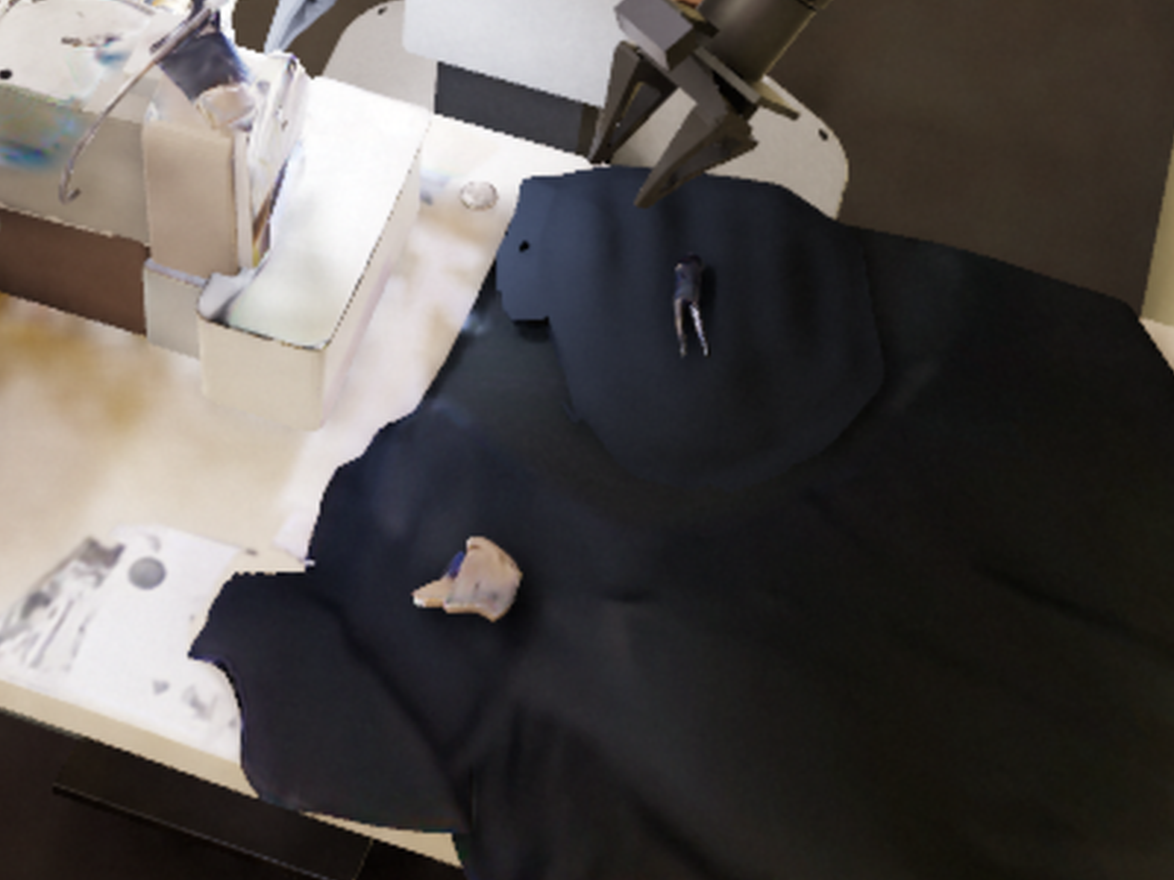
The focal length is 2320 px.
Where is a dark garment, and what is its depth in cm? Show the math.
Position in the image: (829, 359)
Endpoints: (505, 312), (879, 349)
Apparent size = sqrt((879 - 505)^2 + (349 - 312)^2) = 376 px
True size ≈ 23.4 cm
Distance = focal length * true size / apparent size = 2320 * 23.4 / 376 = 144.4 cm
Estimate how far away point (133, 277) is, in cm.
143.6
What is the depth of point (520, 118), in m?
1.680
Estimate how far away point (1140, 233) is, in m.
2.503
